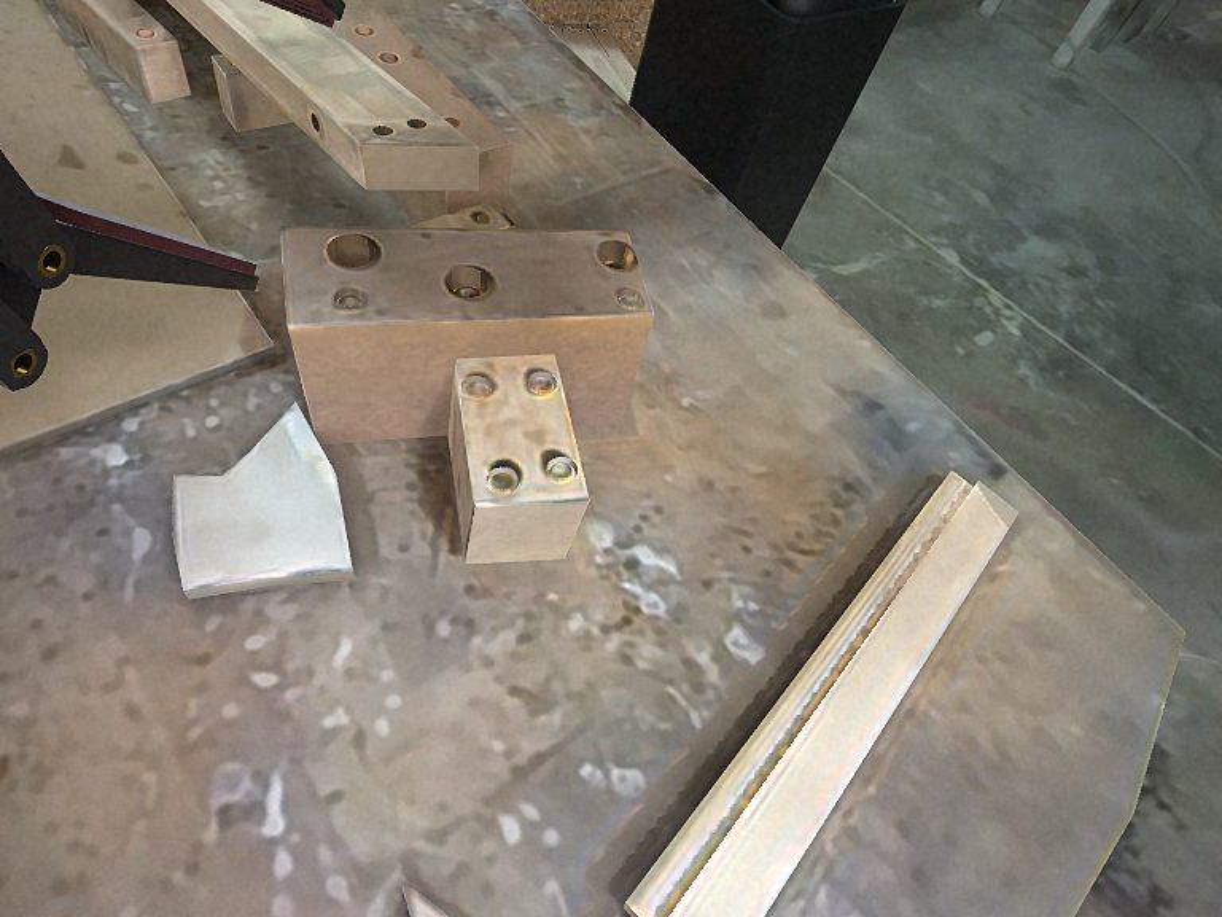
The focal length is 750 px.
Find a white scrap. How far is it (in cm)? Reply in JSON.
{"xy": [288, 532], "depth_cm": 32.2}
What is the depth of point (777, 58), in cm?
59.3
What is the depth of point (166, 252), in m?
0.172
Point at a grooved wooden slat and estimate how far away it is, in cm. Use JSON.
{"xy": [848, 688], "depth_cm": 32.8}
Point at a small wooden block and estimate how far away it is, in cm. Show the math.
Pixel: (516, 479)
Opposite edges: (504, 356), (530, 560)
Apparent span = √((530 - 504)² + (560 - 356)²) = 206 px
Real span ≈ 9.3 cm
Depth = focal length · real span / apparent span = 750 · 9.3 / 206 = 33.9 cm
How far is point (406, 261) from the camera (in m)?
0.324
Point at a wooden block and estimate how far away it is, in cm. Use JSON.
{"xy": [159, 61], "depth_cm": 44.8}
